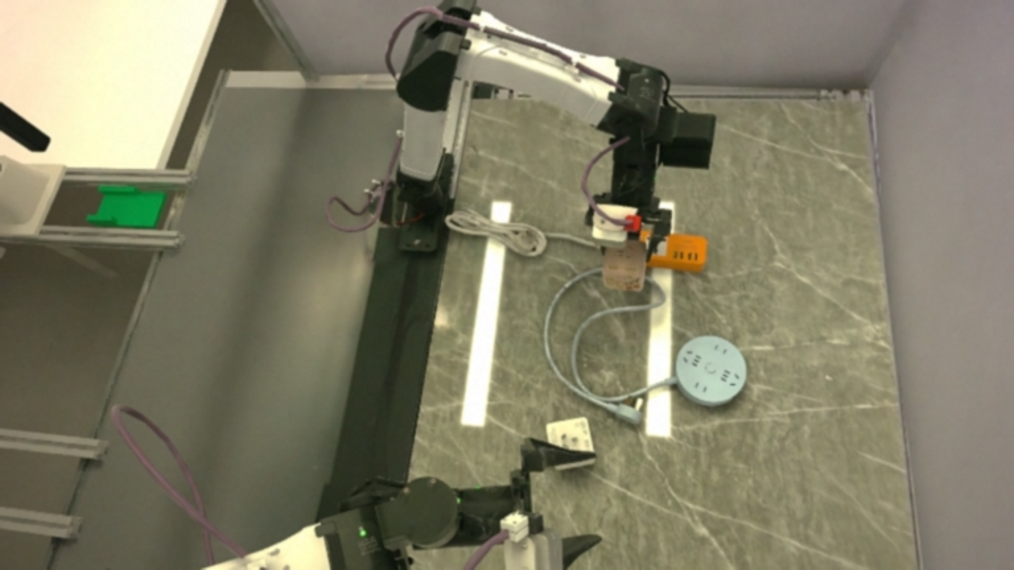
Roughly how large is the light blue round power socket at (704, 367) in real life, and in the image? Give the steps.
Actual size ≈ 9.9 cm
Edge pixels: (678, 353), (740, 387)
Apparent size = √((740 - 678)² + (387 - 353)²) = 71 px
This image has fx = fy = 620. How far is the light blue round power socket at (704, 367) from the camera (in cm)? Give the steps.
Depth = focal length × actual size / apparent size = 620 × 9.9 / 71 = 86.5 cm
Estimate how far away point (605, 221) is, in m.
0.755
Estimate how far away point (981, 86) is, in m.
0.752
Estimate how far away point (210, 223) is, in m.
1.172
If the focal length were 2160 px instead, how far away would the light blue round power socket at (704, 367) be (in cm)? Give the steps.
Depth = focal length × actual size / apparent size = 2160 × 9.9 / 71 = 301.2 cm
